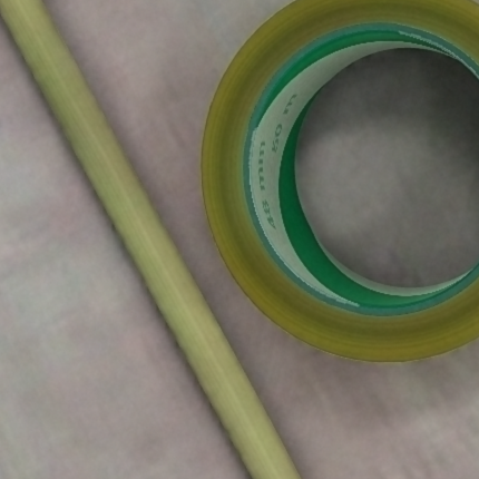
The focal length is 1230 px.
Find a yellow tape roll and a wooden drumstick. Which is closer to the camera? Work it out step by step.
Yellow tape roll: at (275, 107), depth: about 35.0 cm
Wooden drumstick: at (130, 197), depth: about 38.7 cm
Depths: 35.0 < 38.7
Answer: yellow tape roll
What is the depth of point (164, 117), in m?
0.398
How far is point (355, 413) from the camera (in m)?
0.380
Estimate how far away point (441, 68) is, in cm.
37.6
